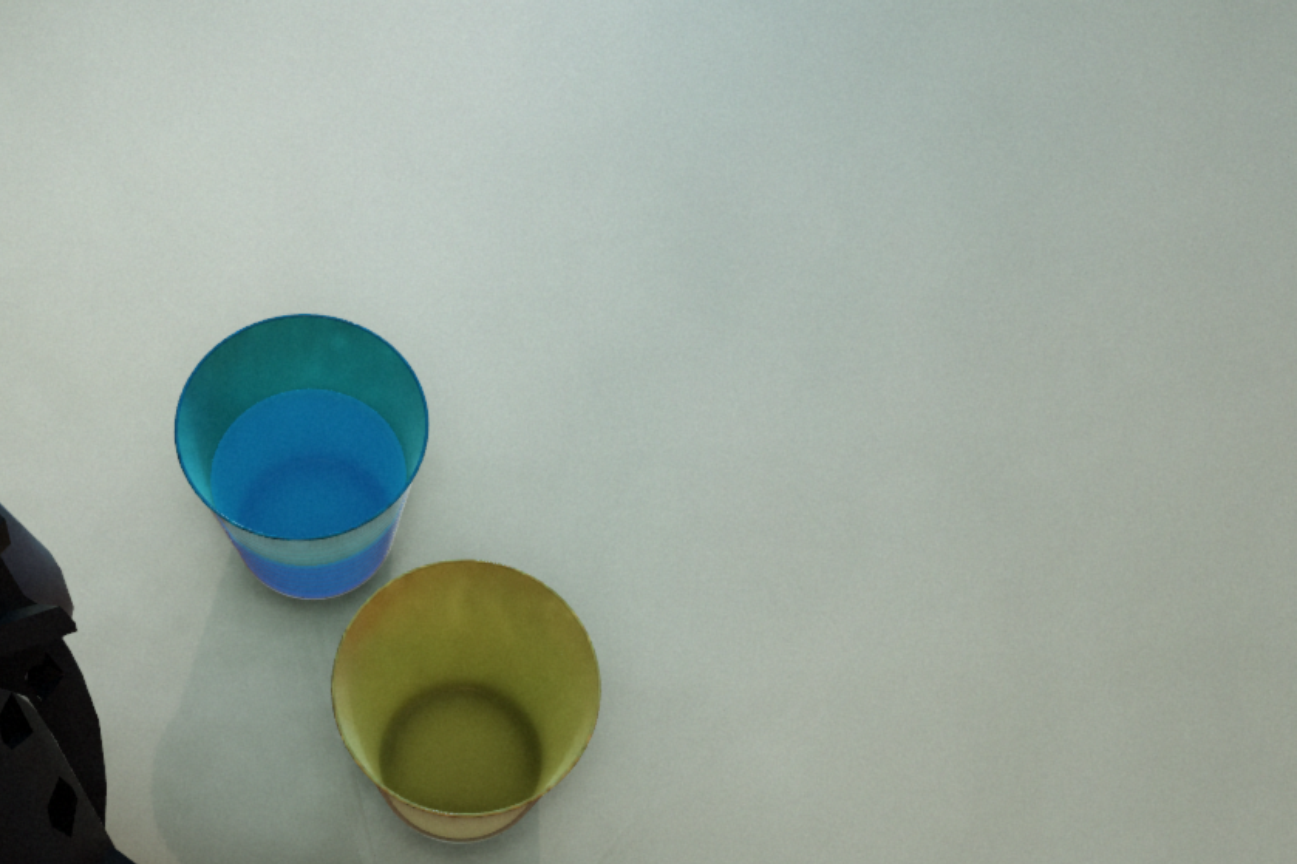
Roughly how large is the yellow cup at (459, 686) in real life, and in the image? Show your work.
Real span: about 8.1 cm
Opposite edges: (373, 593), (553, 786)
Span in pixels = sqrt((553 - 373)^2 + (786 - 593)^2) = 264 px
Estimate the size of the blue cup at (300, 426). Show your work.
Real span: about 8.7 cm
Opposite edges: (235, 332), (388, 553)
Span in pixels = sqrt((388 - 235)^2 + (553 - 332)^2) = 269 px
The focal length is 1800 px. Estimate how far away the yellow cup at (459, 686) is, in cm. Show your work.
Distance = focal length * real span / span in pixels = 1800 * 8.1 / 264 = 55.2 cm
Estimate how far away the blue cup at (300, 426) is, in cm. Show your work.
Distance = focal length * real span / span in pixels = 1800 * 8.7 / 269 = 58.2 cm
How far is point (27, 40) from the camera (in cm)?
70.2
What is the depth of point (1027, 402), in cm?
65.2
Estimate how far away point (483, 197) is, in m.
0.680
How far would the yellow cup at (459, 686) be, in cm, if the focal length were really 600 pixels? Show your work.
Distance = focal length * real span / span in pixels = 600 * 8.1 / 264 = 18.4 cm
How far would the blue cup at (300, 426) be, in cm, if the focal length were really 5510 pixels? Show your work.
Distance = focal length * real span / span in pixels = 5510 * 8.7 / 269 = 178.2 cm
